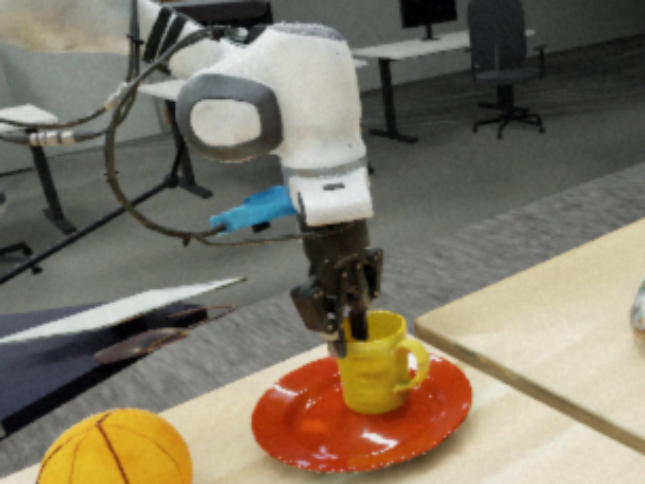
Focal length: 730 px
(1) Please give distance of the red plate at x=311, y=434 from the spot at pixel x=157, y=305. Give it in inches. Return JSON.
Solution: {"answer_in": 23.7}
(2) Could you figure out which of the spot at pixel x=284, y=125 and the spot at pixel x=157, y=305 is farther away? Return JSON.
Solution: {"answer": "spot at pixel x=157, y=305"}
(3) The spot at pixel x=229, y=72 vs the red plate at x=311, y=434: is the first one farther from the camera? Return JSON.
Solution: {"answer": false}
